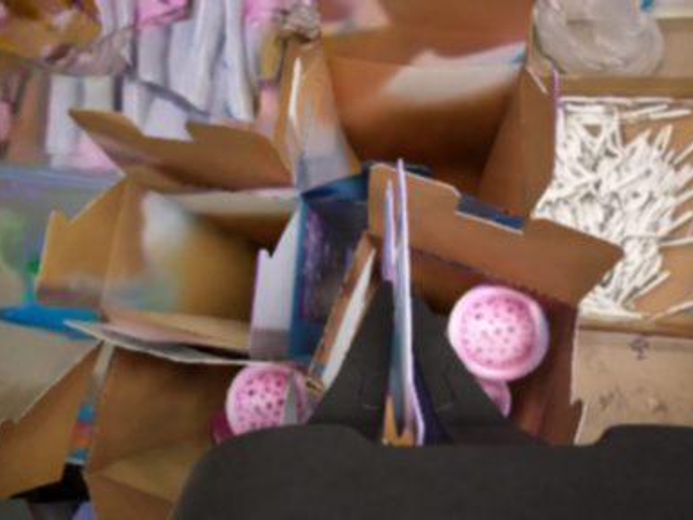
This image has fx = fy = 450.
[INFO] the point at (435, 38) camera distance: 9.7 inches
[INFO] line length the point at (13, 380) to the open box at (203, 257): 22.8 inches
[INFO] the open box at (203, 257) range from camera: 15.1 inches
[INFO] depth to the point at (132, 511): 8.9 inches
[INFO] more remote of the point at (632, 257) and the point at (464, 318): the point at (632, 257)
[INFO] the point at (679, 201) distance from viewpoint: 23.7 inches
